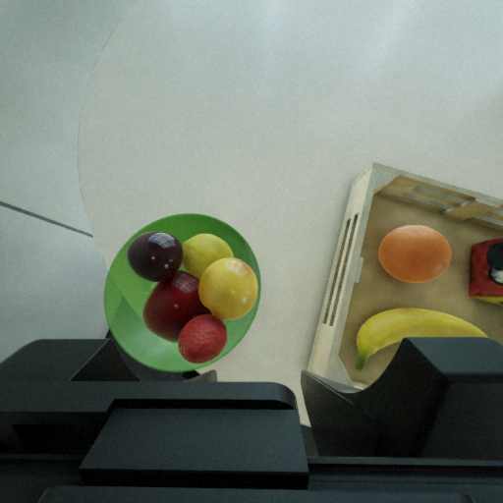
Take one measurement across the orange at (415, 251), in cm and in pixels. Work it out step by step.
Physical size ≈ 6.8 cm
Edge pixels: (415, 225), (415, 282)
Size in pixels = 282 - 225 = 57 px
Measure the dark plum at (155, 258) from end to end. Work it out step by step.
Physical size ≈ 5.0 cm
Edge pixels: (155, 231), (155, 281)
Size in pixels = 281 - 231 = 50 px
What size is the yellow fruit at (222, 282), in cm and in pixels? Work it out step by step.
Physical size ≈ 5.7 cm
Edge pixels: (207, 267), (250, 309)
Size in pixels = sqrt((250 - 207)^2 + (309 - 267)^2) = 60 px
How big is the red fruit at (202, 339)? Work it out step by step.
Physical size ≈ 4.1 cm
Edge pixels: (182, 329), (222, 349)
Size in pixels = sqrt((222 - 182)^2 + (349 - 329)^2) = 45 px
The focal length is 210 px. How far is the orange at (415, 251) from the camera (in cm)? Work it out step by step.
Distance from the camera = focal length * physical size / size in pixels = 210 * 6.8 / 57 = 25.1 cm
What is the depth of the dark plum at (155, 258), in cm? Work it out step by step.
Distance from the camera = focal length * physical size / size in pixels = 210 * 5.0 / 50 = 21.0 cm
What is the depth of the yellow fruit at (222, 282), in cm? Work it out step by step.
Distance from the camera = focal length * physical size / size in pixels = 210 * 5.7 / 60 = 19.9 cm
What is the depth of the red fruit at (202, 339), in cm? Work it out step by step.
Distance from the camera = focal length * physical size / size in pixels = 210 * 4.1 / 45 = 19.1 cm
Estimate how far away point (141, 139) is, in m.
0.333
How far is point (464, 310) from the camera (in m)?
0.292
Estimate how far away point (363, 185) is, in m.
0.281
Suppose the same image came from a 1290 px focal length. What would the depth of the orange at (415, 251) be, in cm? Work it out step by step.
Distance from the camera = focal length * physical size / size in pixels = 1290 * 6.8 / 57 = 153.9 cm
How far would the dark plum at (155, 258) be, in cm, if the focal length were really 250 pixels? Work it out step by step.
Distance from the camera = focal length * physical size / size in pixels = 250 * 5.0 / 50 = 25.0 cm
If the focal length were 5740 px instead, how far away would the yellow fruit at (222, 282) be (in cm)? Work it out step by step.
Distance from the camera = focal length * physical size / size in pixels = 5740 * 5.7 / 60 = 545.3 cm
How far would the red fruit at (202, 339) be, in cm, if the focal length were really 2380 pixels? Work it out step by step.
Distance from the camera = focal length * physical size / size in pixels = 2380 * 4.1 / 45 = 216.8 cm
